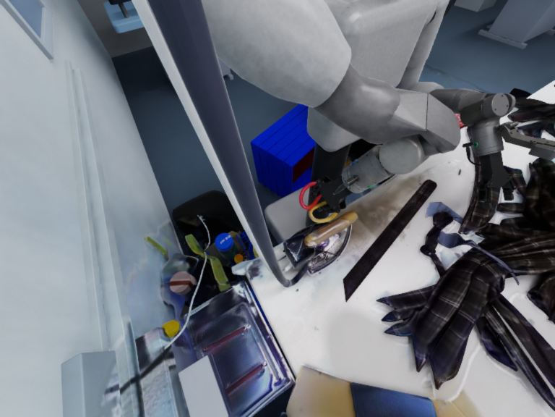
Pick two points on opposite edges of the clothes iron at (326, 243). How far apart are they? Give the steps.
Real span ≈ 14.2 cm
Opposite edges: (314, 223), (336, 260)
Span in the image = sqrt((336 - 314)^2 + (260 - 223)^2) = 43 px
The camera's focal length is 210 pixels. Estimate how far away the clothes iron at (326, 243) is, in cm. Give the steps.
Distance from the camera = focal length * real span / span in the image = 210 * 14.2 / 43 = 69.3 cm
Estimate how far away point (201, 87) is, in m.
0.09
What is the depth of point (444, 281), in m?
0.59
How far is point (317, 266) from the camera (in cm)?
64.3
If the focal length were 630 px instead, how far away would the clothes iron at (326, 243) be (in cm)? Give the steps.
Distance from the camera = focal length * real span / span in the image = 630 * 14.2 / 43 = 208.0 cm
